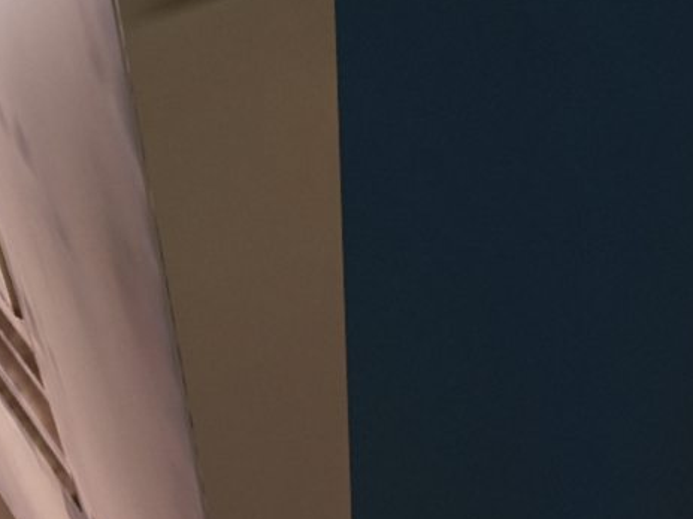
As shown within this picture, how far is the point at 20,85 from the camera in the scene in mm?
159

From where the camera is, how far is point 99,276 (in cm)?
16.8

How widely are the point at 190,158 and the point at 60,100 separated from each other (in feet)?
0.088

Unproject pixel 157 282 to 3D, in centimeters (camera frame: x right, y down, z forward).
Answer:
(-2.7, 0.3, 14.4)

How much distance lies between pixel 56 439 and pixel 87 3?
211mm

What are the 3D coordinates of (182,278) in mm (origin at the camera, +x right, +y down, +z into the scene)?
(-23, 3, 143)

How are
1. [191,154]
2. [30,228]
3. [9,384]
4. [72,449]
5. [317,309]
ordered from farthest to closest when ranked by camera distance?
[9,384] > [72,449] > [30,228] > [317,309] > [191,154]

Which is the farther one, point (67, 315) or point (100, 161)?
point (67, 315)

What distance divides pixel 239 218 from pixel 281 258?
1.3 centimetres

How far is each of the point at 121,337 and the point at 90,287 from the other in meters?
0.011

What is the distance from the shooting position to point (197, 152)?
0.435ft

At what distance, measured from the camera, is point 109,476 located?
233 mm

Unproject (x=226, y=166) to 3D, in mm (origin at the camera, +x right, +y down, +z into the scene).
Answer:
(-16, -13, 137)

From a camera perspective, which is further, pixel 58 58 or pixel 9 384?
pixel 9 384

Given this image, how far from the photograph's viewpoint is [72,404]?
0.771 feet

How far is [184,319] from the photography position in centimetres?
14.7

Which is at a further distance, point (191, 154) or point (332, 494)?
point (332, 494)

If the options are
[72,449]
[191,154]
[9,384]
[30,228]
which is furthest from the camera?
[9,384]

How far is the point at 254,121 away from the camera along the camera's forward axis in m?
0.136

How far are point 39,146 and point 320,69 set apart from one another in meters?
0.055

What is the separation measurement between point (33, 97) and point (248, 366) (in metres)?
0.054

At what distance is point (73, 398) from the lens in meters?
0.230

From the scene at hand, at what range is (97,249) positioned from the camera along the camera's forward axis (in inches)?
6.39
